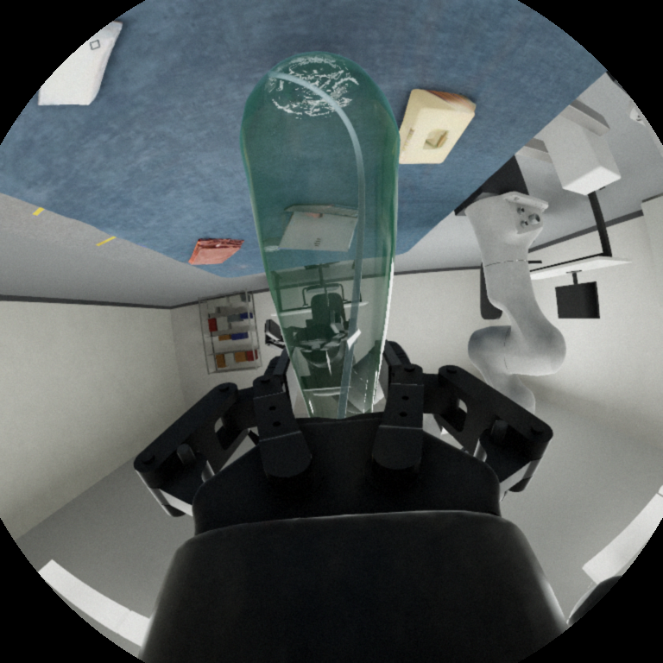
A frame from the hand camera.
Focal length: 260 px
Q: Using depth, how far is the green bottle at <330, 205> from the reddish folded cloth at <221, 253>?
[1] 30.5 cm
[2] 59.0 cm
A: 2
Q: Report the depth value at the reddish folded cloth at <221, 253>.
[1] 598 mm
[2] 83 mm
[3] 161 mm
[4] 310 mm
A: 1
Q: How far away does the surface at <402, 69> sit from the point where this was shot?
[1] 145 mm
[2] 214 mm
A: 1
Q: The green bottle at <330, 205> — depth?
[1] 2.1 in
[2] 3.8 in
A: 2
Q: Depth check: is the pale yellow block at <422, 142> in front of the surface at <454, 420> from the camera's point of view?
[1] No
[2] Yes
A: 1
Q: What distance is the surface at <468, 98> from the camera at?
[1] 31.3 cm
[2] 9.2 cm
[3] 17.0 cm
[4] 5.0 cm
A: 3
